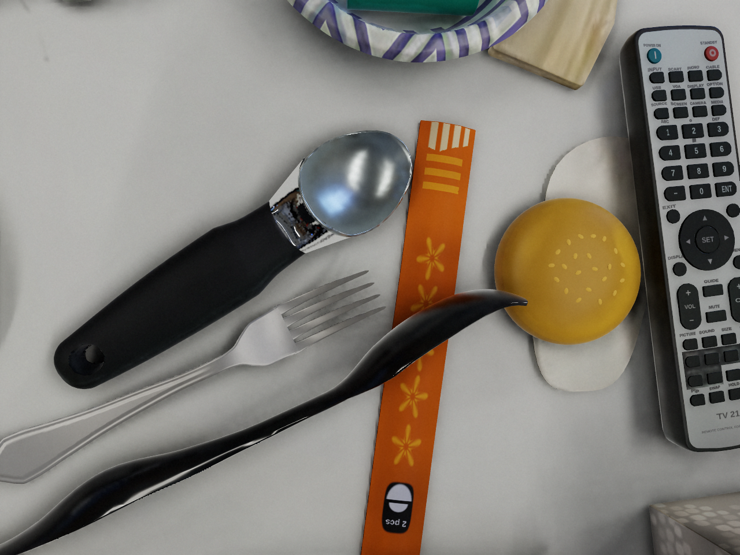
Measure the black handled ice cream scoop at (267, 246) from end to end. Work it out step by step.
Actual size ~ 18.2 cm
Opposite edges: (76, 388), (405, 144)
Apparent size = sqrt((405 - 76)**2 + (388 - 144)**2) = 410 px
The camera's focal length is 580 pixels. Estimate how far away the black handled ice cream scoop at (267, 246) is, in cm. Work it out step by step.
Distance = focal length * actual size / apparent size = 580 * 18.2 / 410 = 25.7 cm
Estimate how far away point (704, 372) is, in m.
0.275
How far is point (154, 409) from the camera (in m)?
0.269
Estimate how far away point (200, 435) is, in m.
0.271
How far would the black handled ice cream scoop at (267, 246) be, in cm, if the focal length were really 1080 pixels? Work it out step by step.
Distance = focal length * actual size / apparent size = 1080 * 18.2 / 410 = 47.9 cm
